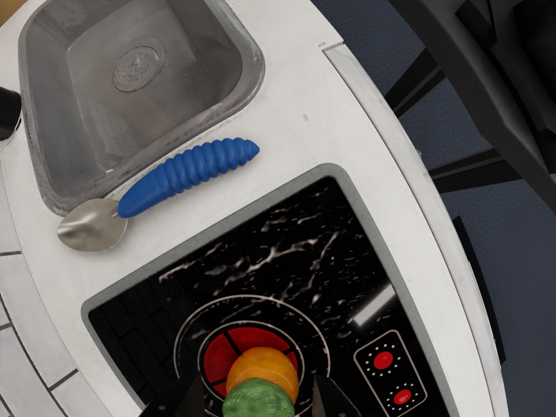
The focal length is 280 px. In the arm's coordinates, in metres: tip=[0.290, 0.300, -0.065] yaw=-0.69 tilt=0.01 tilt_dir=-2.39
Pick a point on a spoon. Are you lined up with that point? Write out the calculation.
Spoon: pixel (89, 229)
Spot straight below the gripper: (260, 366)
Gap right in the image ≈ -0.112 m
Gap up in the image ≈ 0.080 m
Image right, in the arm's axes = (cos(yaw), sin(yaw)) = (cos(-0.69), sin(-0.69)) = (0.771, -0.637)
Image up, in the arm's axes = (-sin(yaw), cos(yaw)) = (0.637, 0.771)
Move = gap right * image right + gap up * image up = -0.112 * (0.771, -0.637) + 0.080 * (0.637, 0.771) = (-0.035, 0.133) m
Target = tip + move = (0.290, 0.300) + (-0.035, 0.133) = (0.255, 0.433) m
Distance to move = sqrt((-0.035)^2 + 0.133^2) = 0.138 m
Lined up (within 0.02 m)? 0.138 >= 0.02, so no
